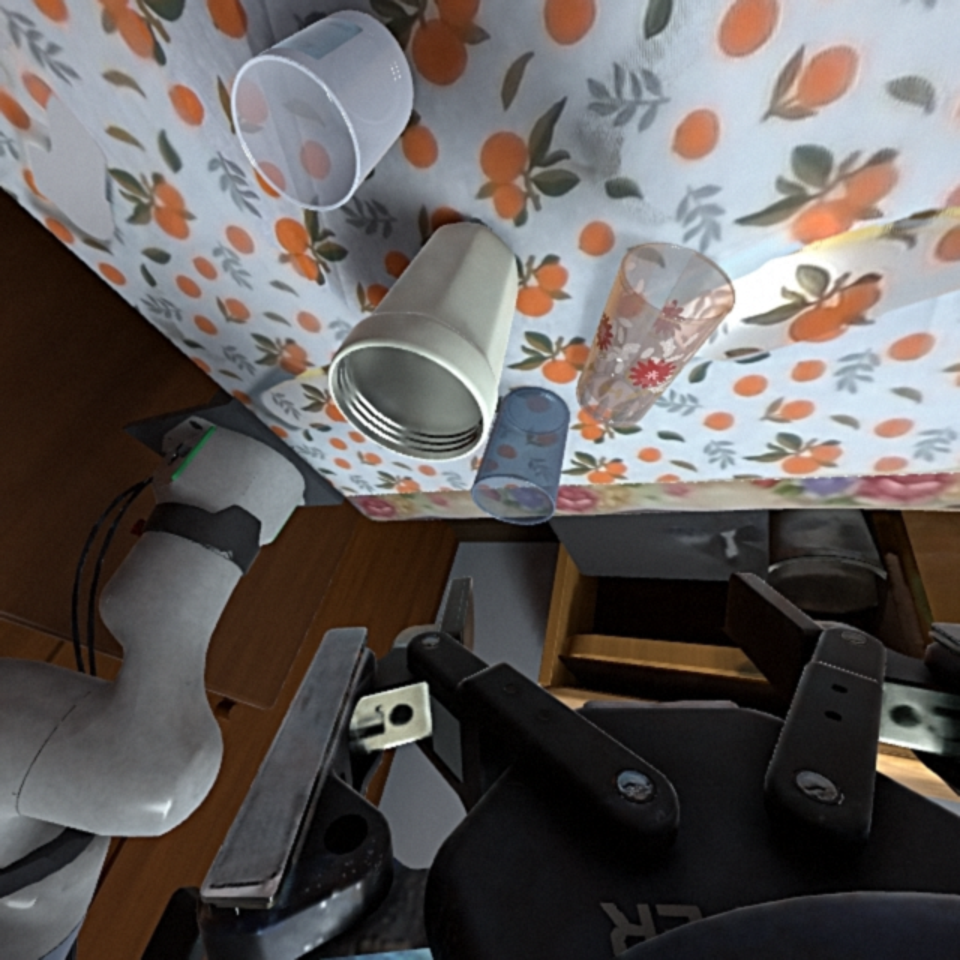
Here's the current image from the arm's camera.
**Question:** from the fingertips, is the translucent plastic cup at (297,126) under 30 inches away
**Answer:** yes

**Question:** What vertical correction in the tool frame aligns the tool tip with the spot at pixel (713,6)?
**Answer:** 8.8 inches up

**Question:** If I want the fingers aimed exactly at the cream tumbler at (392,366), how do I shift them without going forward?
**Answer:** 4.0 inches left, then 3.1 inches up

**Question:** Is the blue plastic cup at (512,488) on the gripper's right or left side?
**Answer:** left

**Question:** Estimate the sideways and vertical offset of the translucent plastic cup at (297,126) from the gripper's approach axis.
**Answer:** 5.5 inches left, then 7.8 inches up

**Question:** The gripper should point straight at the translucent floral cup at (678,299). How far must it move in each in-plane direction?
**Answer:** 3.1 inches right, then 4.8 inches up

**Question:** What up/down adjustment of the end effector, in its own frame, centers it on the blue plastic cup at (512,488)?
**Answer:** 0.9 inches down

